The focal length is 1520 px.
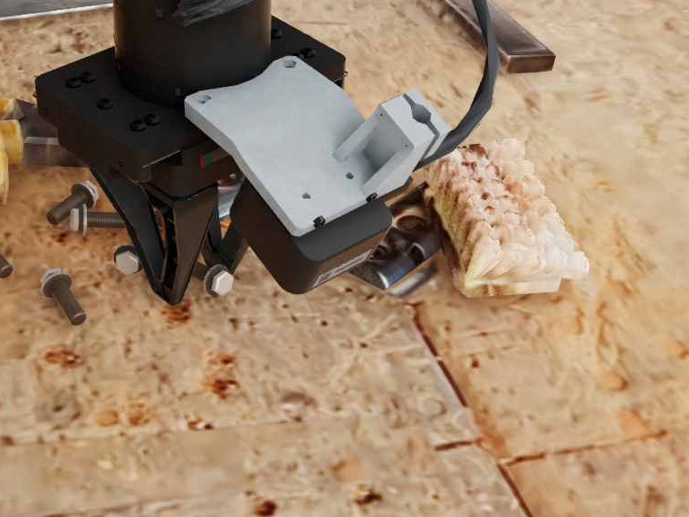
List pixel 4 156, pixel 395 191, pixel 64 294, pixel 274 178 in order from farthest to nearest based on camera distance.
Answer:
pixel 4 156, pixel 64 294, pixel 395 191, pixel 274 178

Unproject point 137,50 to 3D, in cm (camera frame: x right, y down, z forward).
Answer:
(-7.3, -7.3, 53.3)

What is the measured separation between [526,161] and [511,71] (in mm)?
140

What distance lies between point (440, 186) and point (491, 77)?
8.9 cm

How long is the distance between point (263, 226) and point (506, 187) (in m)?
0.18

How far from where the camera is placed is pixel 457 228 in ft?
2.12

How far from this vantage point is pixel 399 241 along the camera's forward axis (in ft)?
2.15

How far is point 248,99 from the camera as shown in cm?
53.2

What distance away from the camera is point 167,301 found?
2.010 ft

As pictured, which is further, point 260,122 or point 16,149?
point 16,149

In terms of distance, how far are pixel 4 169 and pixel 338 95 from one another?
0.18 metres

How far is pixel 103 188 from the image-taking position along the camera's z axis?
59.4 centimetres

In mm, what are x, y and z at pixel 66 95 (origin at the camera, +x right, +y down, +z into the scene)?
(-100, -59, 545)

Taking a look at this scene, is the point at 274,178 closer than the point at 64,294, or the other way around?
the point at 274,178

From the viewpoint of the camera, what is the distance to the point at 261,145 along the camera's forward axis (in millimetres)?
513

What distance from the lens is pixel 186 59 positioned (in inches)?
20.81

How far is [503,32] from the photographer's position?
0.82 m
